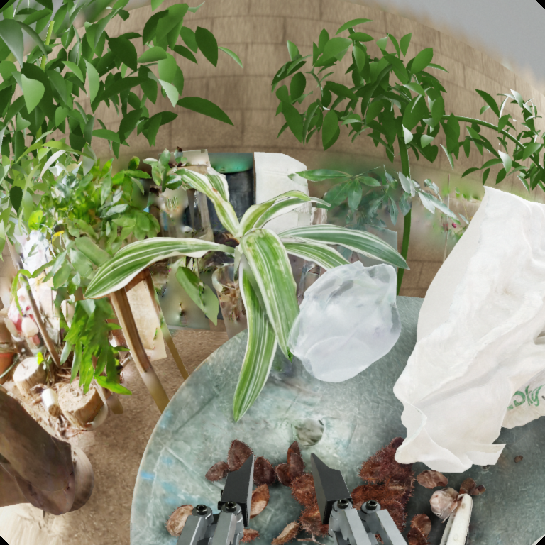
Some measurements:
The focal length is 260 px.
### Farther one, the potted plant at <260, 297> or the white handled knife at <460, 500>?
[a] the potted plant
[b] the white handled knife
[a] the potted plant

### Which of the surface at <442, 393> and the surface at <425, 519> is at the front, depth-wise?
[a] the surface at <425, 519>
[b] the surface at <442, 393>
[a] the surface at <425, 519>

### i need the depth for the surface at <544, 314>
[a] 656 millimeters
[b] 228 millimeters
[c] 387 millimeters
[b] 228 millimeters

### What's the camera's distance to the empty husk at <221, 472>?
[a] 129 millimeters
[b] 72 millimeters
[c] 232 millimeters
[c] 232 millimeters

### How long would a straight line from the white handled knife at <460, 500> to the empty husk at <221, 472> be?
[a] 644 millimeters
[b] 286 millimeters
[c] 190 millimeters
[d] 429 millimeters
[b] 286 millimeters

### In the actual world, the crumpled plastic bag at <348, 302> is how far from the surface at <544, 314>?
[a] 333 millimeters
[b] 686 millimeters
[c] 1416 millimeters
[a] 333 millimeters

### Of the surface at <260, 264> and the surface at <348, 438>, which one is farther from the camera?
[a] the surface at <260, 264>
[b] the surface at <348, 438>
[a] the surface at <260, 264>

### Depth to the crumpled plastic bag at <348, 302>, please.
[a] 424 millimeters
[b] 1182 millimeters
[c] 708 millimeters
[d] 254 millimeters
[a] 424 millimeters

